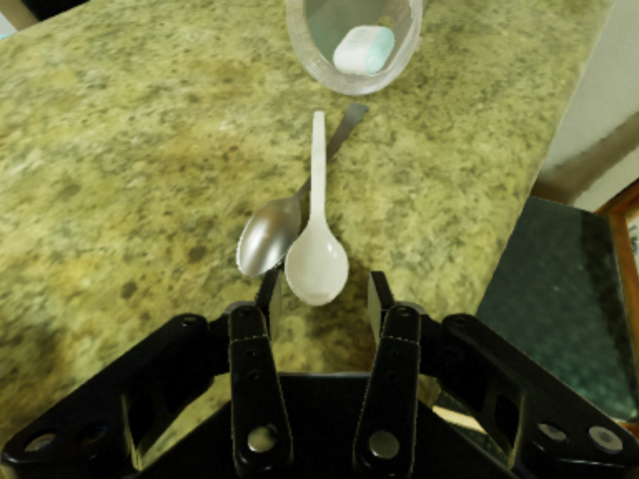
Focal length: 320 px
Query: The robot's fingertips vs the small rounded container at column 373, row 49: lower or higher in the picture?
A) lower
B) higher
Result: A) lower
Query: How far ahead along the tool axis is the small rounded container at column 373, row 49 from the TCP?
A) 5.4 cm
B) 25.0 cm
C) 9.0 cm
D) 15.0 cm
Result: D) 15.0 cm
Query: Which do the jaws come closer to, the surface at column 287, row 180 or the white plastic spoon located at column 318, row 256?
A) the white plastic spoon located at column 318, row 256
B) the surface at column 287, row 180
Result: A) the white plastic spoon located at column 318, row 256
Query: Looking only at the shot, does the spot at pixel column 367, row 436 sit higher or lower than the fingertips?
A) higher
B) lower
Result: B) lower
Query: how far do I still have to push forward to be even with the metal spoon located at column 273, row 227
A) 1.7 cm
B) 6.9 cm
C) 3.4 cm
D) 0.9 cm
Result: C) 3.4 cm
